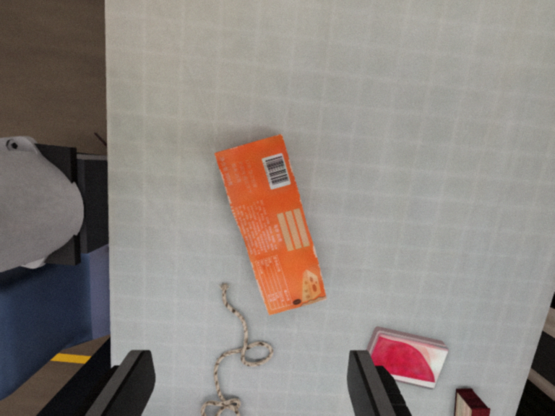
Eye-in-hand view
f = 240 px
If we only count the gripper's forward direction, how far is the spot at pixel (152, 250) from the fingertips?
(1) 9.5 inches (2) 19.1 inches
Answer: (1)
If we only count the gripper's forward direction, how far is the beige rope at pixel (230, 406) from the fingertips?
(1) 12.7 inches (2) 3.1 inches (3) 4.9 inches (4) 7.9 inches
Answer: (4)
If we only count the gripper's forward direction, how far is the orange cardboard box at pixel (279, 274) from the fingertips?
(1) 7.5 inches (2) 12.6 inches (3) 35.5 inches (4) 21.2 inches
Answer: (1)
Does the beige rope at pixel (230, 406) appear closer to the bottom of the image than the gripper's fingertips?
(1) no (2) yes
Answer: (2)
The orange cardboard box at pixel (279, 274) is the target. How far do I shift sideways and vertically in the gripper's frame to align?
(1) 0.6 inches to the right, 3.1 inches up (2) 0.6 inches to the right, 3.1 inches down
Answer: (2)
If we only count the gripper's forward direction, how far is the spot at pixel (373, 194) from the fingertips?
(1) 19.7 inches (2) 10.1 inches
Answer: (2)
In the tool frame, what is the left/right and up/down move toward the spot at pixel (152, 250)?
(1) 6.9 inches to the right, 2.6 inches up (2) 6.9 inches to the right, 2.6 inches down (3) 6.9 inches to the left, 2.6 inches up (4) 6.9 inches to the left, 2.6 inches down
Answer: (4)
